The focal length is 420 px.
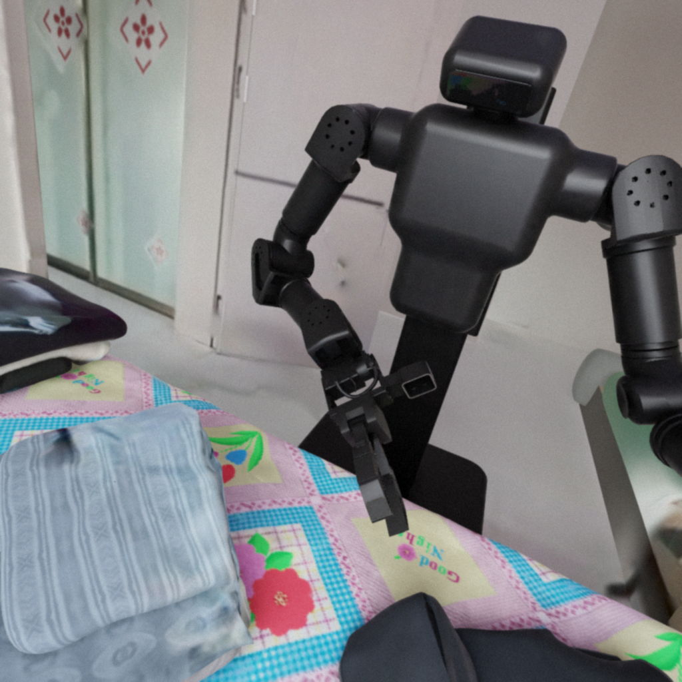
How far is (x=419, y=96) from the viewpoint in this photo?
184.2cm

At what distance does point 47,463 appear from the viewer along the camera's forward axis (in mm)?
494

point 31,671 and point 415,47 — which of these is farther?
point 415,47

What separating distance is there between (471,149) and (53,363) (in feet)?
2.72

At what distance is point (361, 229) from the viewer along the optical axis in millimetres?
2086

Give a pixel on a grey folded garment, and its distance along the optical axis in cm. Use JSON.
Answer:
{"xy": [205, 672], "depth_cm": 41.3}

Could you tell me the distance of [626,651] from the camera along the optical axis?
54.8 cm

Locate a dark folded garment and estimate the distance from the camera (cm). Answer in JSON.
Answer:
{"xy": [30, 297], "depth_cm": 81.7}

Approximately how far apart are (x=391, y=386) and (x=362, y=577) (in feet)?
0.87

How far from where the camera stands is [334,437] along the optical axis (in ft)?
4.45

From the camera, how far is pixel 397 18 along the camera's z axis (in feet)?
5.64

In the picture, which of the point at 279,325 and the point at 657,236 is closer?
the point at 657,236

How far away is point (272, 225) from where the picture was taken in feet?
6.78

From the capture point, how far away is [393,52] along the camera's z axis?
1.77 meters

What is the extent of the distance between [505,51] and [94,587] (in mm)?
770

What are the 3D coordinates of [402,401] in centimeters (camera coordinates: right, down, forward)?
(15.8, 15.6, 106.9)

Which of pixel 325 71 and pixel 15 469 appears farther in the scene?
pixel 325 71

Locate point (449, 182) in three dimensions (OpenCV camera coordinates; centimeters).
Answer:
(17.3, -25.4, 66.7)

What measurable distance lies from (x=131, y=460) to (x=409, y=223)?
0.55m
